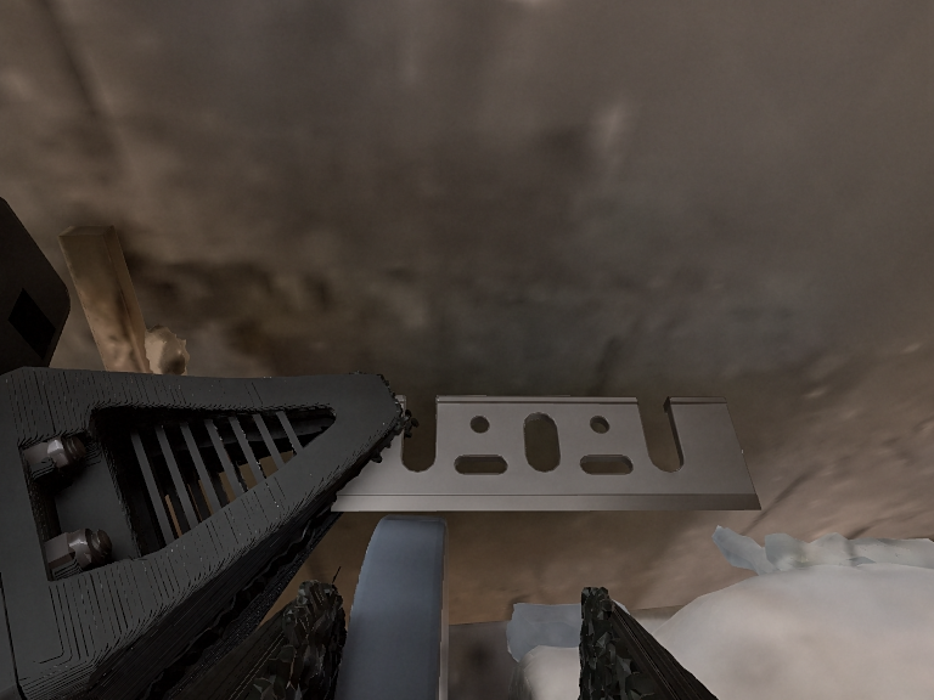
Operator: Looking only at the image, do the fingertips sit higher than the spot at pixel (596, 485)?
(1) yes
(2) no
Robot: (2) no
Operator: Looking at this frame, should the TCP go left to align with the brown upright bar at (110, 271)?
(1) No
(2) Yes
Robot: (2) Yes
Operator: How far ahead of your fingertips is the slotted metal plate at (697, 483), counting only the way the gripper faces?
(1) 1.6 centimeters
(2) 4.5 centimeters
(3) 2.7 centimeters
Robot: (2) 4.5 centimeters
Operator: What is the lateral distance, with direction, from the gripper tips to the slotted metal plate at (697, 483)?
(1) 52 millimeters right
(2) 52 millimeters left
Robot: (1) 52 millimeters right
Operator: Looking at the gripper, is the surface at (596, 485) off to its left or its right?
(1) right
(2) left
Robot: (1) right
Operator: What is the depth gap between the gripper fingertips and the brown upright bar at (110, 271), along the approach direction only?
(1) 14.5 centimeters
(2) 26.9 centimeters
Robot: (1) 14.5 centimeters
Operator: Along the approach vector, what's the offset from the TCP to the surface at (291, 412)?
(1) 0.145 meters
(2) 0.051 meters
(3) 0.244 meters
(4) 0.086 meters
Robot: (2) 0.051 meters
